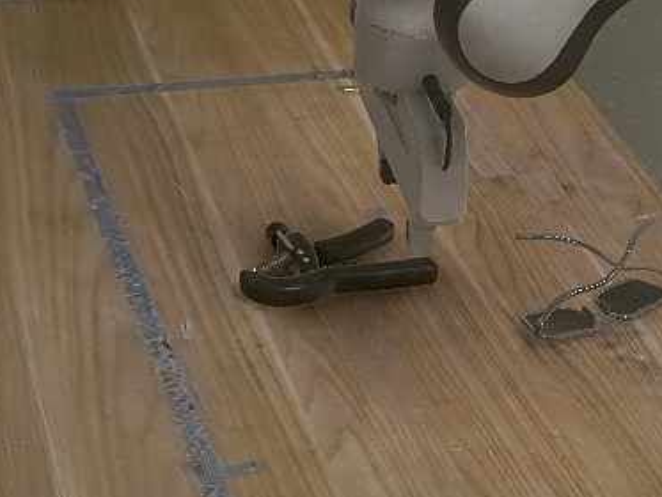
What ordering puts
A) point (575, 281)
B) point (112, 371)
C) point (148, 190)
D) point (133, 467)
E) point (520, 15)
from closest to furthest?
point (520, 15) → point (133, 467) → point (112, 371) → point (575, 281) → point (148, 190)

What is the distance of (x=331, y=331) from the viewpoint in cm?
143.9

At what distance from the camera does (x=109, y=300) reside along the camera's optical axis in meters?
1.462

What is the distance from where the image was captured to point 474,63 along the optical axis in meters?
1.209

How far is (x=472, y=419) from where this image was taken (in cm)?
134.7

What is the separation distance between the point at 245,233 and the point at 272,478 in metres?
0.327

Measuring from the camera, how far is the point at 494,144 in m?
1.718

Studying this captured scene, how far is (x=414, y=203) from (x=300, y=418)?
169mm

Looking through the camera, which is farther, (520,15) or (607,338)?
(607,338)

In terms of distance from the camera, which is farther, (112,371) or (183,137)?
(183,137)

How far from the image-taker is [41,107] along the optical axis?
5.711ft

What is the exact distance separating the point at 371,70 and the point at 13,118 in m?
0.490

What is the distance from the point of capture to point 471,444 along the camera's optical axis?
4.334 ft

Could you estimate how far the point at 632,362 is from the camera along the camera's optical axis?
1418 mm

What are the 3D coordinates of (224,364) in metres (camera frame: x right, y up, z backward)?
(-0.077, -0.084, -1.394)

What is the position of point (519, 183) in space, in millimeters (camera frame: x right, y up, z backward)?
(162, 56, -1656)

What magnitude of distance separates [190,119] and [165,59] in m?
0.130
